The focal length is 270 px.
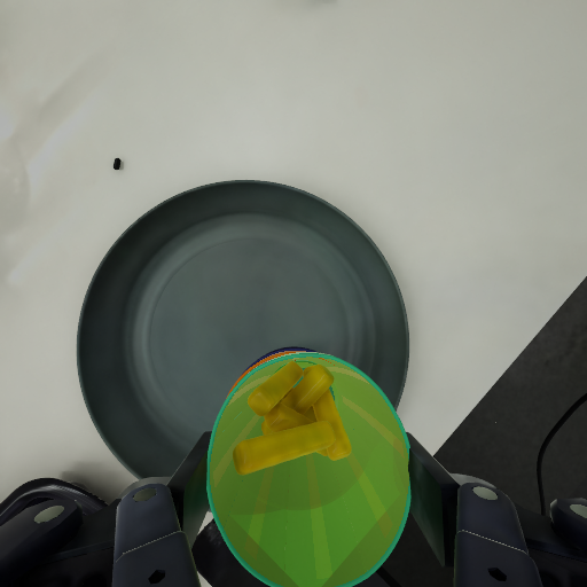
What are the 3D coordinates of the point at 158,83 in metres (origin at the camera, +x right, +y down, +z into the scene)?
(-0.126, -0.197, 0.254)

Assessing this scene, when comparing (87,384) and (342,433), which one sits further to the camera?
(87,384)

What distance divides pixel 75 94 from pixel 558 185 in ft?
1.512

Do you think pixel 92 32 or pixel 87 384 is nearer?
pixel 87 384

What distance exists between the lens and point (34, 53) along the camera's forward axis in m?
0.253

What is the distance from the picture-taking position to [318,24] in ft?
0.858

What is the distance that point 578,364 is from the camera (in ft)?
3.405

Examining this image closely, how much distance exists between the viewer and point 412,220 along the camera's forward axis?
252 mm

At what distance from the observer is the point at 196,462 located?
3.43 inches

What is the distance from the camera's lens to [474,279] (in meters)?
0.250

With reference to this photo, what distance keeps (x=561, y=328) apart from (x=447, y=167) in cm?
121.1

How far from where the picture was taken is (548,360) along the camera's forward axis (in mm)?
1036

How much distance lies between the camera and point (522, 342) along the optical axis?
0.813ft

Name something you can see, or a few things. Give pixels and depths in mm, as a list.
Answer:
- yellow toy fries (327, 404): 149 mm
- toy chip (311, 439): 125 mm

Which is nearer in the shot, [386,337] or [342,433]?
[342,433]

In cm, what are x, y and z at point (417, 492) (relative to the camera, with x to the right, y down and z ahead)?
(4.1, 6.5, 8.9)

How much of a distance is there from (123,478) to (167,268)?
0.601 feet

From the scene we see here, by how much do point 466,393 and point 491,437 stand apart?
3.488 ft
